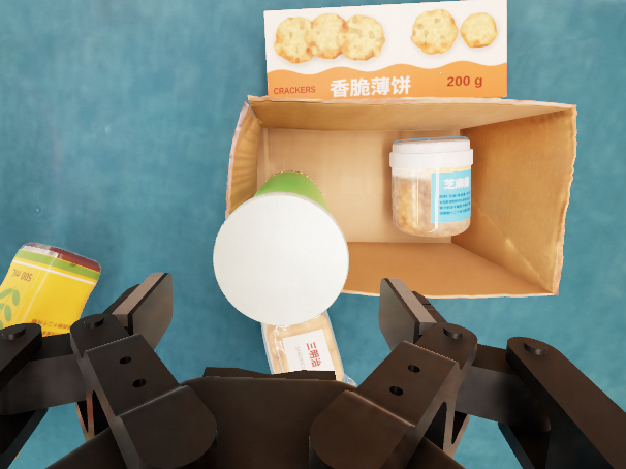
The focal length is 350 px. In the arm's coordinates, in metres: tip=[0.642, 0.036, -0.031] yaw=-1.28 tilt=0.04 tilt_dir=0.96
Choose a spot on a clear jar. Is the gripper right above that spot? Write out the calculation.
Clear jar: pixel (412, 214)
Where the gripper would land: (279, 259)
Offset right in the image ≈ 0.120 m
Offset up in the image ≈ 0.002 m
Image right, in the arm's axes = (cos(yaw), sin(yaw)) = (cos(-1.28), sin(-1.28)) = (0.287, -0.958)
Image up, in the arm's axes = (-sin(yaw), cos(yaw)) = (0.958, 0.287)
Move = offset right × image right + offset up × image up = 0.120 × (0.287, -0.958) + 0.002 × (0.958, 0.287) = (0.036, -0.114) m
Target = tip + move = (0.642, 0.036) + (0.036, -0.114) = (0.678, -0.078) m
Length of the move = √(0.036² + (-0.114)²) = 0.120 m
Lined up (within 0.02 m)? 0.120 ≥ 0.02, so no
